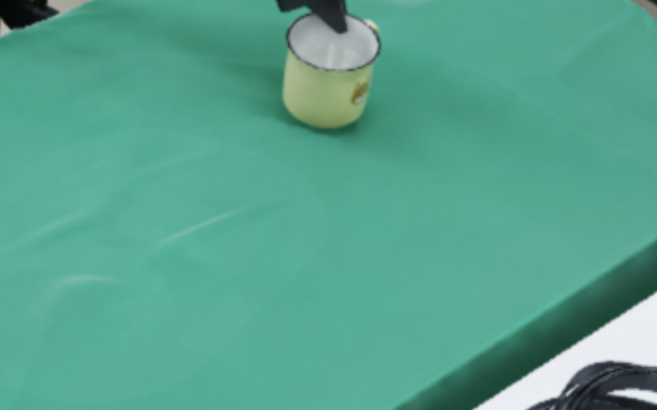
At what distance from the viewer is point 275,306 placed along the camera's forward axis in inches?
123.05

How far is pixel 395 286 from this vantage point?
3.179m

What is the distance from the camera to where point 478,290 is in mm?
3190

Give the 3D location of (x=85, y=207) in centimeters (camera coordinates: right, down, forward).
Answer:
(-23.4, 0.3, 323.4)

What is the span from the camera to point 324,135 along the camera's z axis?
3.413 metres

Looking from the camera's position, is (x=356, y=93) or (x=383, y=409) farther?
(x=356, y=93)

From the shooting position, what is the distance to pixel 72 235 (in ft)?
10.477

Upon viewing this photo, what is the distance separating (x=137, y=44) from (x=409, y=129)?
313 millimetres

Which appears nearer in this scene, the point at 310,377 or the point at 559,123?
the point at 310,377

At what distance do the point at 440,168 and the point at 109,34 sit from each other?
40.7cm

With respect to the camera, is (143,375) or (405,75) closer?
(143,375)

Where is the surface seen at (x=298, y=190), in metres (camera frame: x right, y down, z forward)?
(-0.029, -0.015, 3.311)

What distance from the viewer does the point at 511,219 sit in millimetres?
3312

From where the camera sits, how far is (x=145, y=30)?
11.681 feet

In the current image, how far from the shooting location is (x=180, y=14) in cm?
360.2

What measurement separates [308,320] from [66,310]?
0.744 ft

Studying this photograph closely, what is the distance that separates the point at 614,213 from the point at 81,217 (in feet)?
1.759
